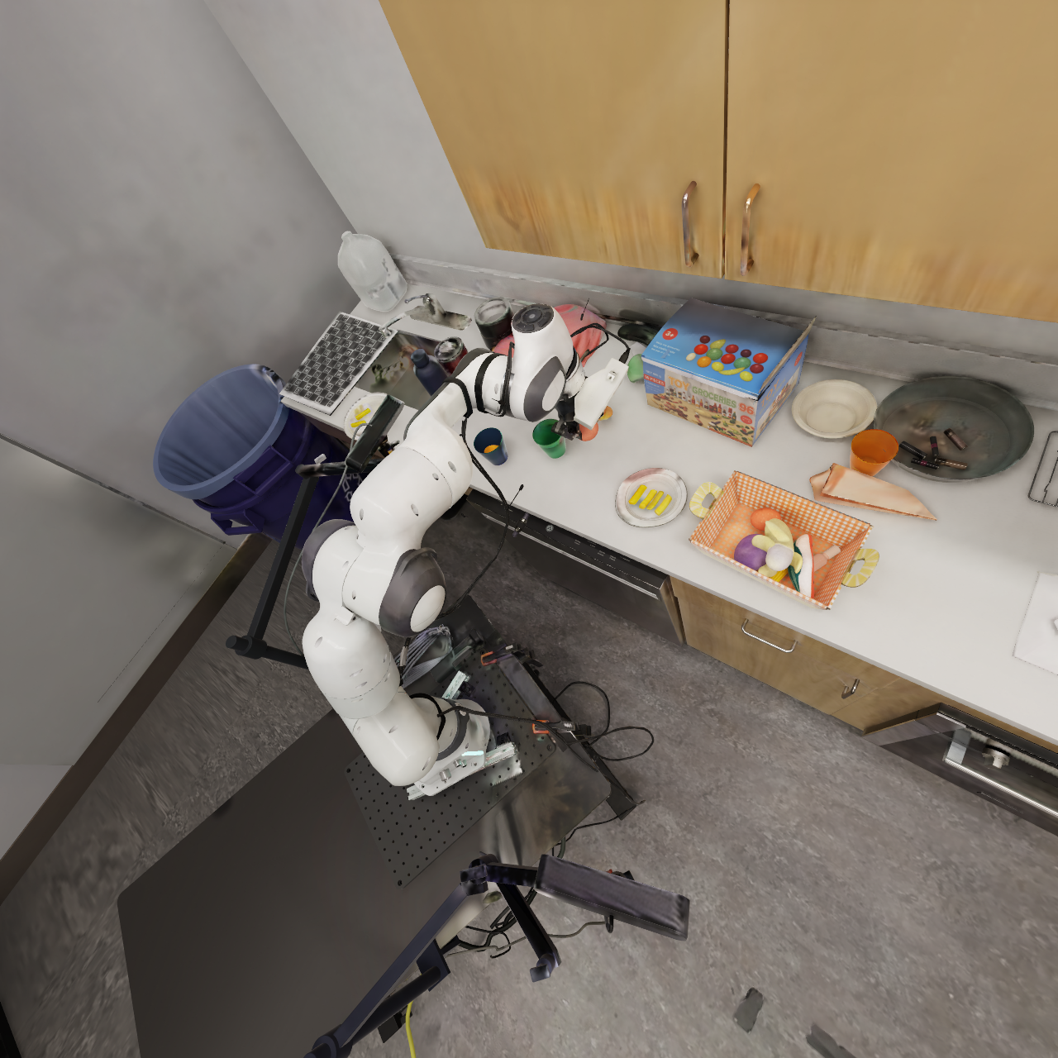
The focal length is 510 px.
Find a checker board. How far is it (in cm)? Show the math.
Position in the image: (339, 370)
Edges: (307, 405), (369, 320)
Apparent size = √((369 - 307)² + (405 - 320)²) = 105 px
Physical size ≈ 38.1 cm
Depth = focal length · physical size / apparent size = 510 · 38.1 / 105 = 185.1 cm
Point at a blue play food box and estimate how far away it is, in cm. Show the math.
Position in the image: (698, 368)
Edges: (648, 346), (797, 385)
Apparent size = √((797 - 648)² + (385 - 346)²) = 154 px
Physical size ≈ 34.8 cm
Depth = focal length · physical size / apparent size = 510 · 34.8 / 154 = 115.2 cm
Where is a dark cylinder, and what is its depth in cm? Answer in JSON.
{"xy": [482, 314], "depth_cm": 151.7}
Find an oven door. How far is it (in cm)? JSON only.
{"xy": [978, 780], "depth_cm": 119.1}
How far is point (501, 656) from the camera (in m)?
1.243
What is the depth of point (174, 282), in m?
1.998
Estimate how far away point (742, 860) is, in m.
1.538
